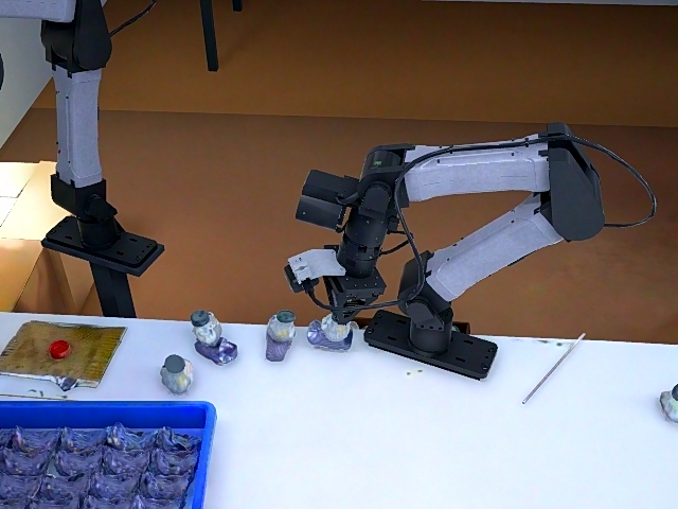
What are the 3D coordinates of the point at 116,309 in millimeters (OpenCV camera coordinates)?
(-418, 102, 1534)

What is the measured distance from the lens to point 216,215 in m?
2.819

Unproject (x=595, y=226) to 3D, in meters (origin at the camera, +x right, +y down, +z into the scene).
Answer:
(0.320, -0.035, 1.021)

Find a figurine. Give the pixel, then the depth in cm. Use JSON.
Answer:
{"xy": [331, 330], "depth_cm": 123.2}

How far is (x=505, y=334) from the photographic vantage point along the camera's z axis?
237.0 cm

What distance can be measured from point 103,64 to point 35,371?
47.9 cm

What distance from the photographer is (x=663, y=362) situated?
1248mm

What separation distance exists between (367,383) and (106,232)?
1.771ft

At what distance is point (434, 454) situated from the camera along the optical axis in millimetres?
1121

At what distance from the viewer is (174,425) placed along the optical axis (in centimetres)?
113.2

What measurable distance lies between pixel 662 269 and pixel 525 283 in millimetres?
446

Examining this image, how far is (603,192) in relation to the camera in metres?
2.907

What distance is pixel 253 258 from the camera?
264.3 centimetres

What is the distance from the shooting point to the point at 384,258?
2.638m

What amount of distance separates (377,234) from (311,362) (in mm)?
254

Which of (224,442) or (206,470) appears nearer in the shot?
(206,470)

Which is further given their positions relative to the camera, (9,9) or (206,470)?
(9,9)

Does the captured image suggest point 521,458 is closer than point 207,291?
Yes
